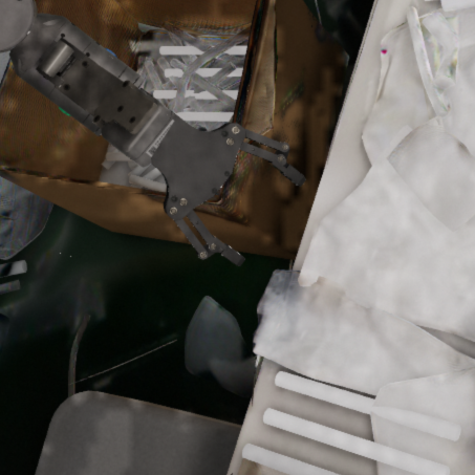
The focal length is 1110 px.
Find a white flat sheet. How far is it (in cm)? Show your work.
Pixel: (292, 320)
Endpoints: (349, 387), (383, 310)
Size in the image = √((383 − 349)² + (387 − 310)²) = 84 px
True size ≈ 8.1 cm
Depth = focal length × true size ÷ size in the image = 1110 × 8.1 ÷ 84 = 107.0 cm
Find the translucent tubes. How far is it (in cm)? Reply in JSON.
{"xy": [219, 84], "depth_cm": 186.6}
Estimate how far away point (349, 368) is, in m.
1.075
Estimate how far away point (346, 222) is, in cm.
111.9
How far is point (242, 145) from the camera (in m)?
0.876
